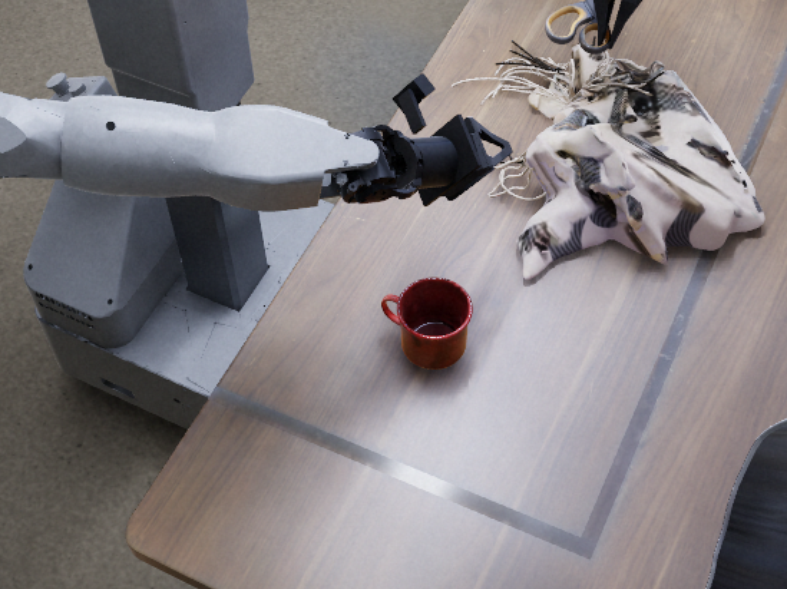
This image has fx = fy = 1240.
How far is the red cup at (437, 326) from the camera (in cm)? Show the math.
Actual size ≈ 11.2 cm
Opposite edges: (414, 280), (455, 362)
Apparent size = √((455 - 414)² + (362 - 280)²) = 92 px
Depth = focal length × actual size / apparent size = 1240 × 11.2 / 92 = 151.0 cm
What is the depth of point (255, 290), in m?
2.386
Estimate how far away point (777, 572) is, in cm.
102.7
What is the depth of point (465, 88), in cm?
178.4
